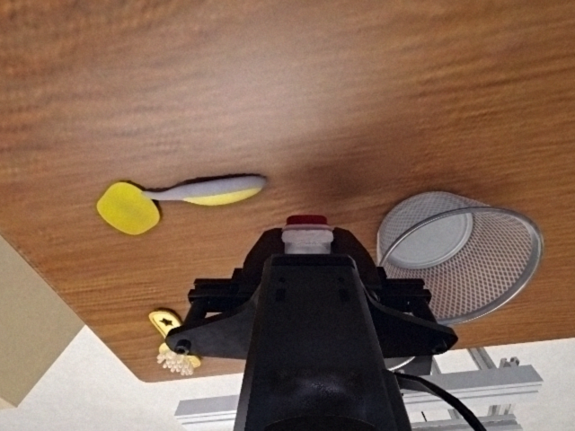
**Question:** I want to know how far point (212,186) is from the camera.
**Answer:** 19.3 cm.

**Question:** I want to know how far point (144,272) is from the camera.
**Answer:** 26.0 cm.

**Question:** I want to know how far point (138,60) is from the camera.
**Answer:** 16.6 cm.

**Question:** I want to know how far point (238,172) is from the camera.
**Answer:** 20.1 cm.

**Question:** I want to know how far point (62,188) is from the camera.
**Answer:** 21.5 cm.

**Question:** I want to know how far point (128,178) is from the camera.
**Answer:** 20.8 cm.

